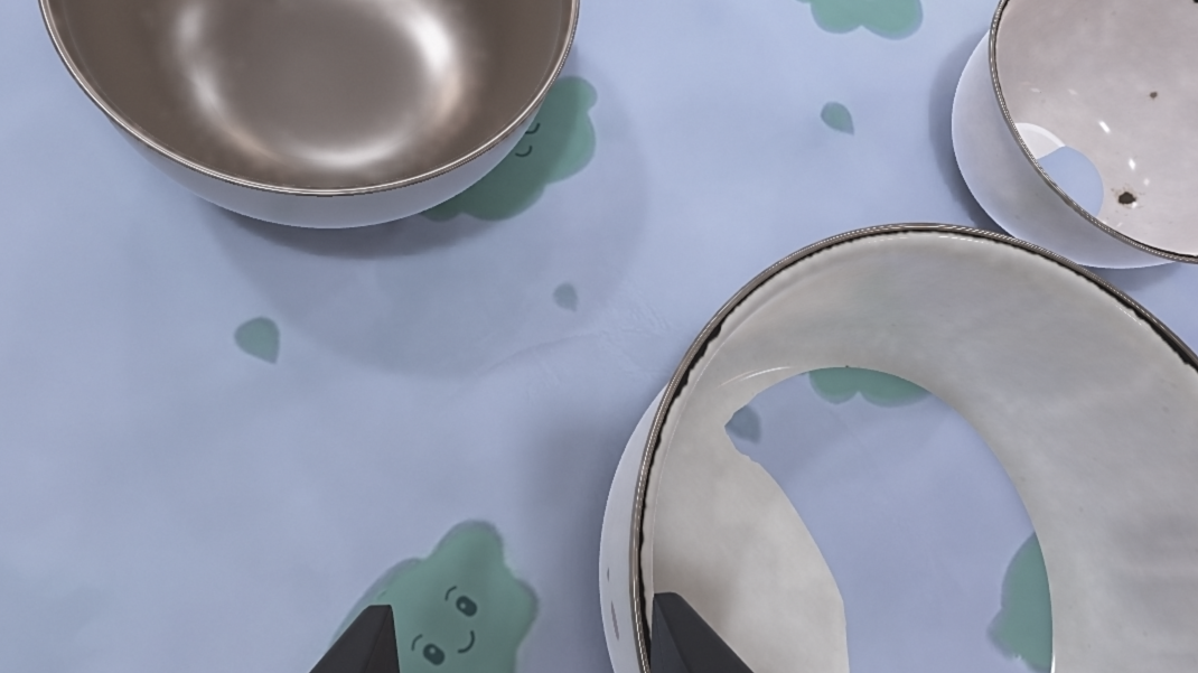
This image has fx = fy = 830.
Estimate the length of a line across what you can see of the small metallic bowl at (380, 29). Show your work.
Real size ≈ 12.4 cm
Edge pixels: (45, 29), (576, 29)
Apparent size = 576 − 45 = 531 px
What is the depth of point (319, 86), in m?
0.251
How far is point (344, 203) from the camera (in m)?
0.193
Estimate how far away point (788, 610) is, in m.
0.230
